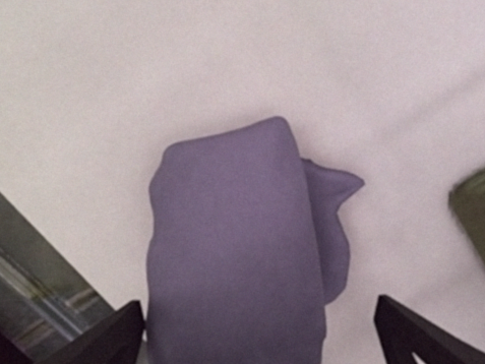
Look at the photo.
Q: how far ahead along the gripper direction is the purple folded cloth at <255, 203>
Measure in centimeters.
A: Approx. 0.5 cm.
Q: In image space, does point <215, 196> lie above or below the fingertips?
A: Point <215, 196> appears above the fingertips in the image.
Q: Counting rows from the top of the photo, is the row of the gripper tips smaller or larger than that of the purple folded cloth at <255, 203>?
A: The row number is larger for the gripper tips.
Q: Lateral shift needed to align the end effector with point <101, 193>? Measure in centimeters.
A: That's 8.2 cm to the left.
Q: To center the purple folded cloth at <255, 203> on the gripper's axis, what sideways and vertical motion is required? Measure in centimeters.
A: That's 0.2 cm to the left and 4.3 cm up.
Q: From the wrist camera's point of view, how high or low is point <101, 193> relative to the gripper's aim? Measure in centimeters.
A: I'd say 2.6 cm up.
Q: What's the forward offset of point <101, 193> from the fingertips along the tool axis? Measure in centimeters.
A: Still 5.5 cm.
